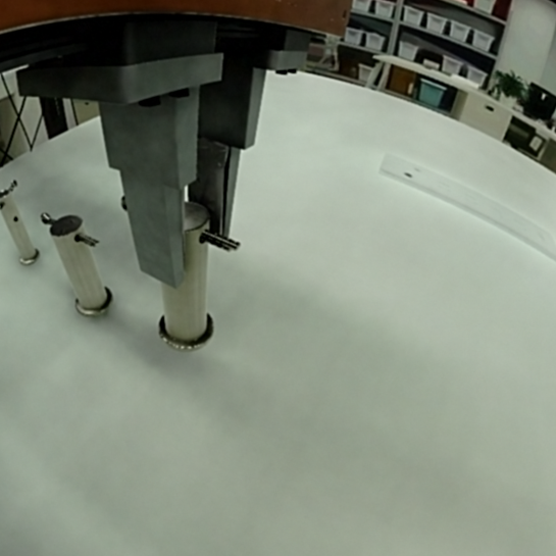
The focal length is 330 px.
### Find which of the spot at pixel x=294, y=119 and the spot at pixel x=91, y=270 lies farther from the camera.
the spot at pixel x=294, y=119

### Report the point-to-point distance between the spot at pixel x=372, y=235 and the spot at pixel x=453, y=437. Don't use digits.
one hundred eighty-three millimetres

### Is the spot at pixel x=453, y=437 further back in the scene than the spot at pixel x=319, y=190?
no

### What's the distance from my viewpoint to the spot at pixel x=81, y=540? Don't use digits.
ninety-four millimetres

